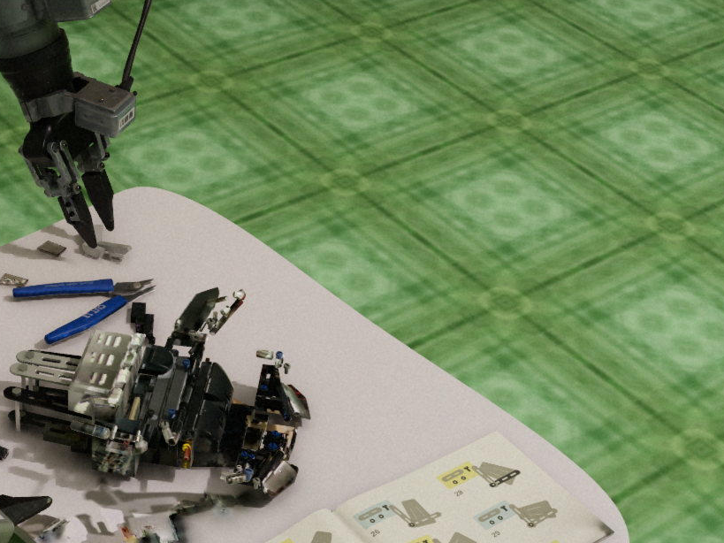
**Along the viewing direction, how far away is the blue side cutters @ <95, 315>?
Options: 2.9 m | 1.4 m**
1.4 m

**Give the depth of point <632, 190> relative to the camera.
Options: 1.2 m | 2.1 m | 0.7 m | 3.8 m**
2.1 m

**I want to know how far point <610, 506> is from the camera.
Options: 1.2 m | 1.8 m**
1.2 m

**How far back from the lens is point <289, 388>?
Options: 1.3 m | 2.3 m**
1.3 m

